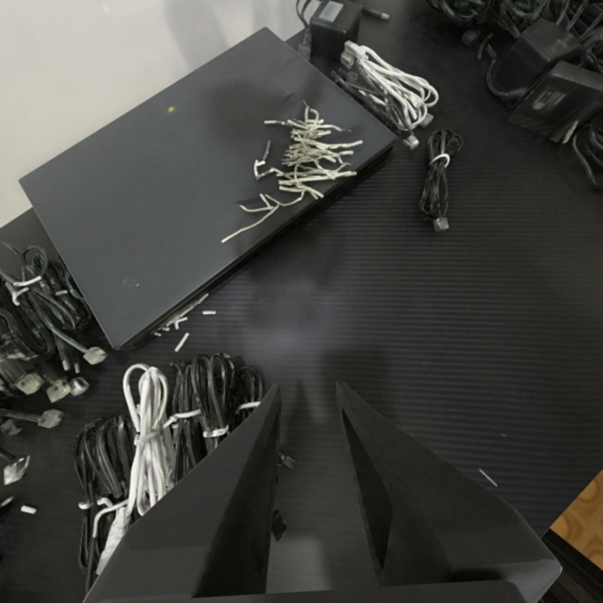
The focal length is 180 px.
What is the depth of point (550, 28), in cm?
19.0
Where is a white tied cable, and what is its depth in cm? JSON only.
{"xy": [151, 460], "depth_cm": 12.5}
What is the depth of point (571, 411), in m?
0.16
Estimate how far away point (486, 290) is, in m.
0.18
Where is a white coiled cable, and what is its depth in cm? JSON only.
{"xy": [355, 49], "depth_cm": 20.1}
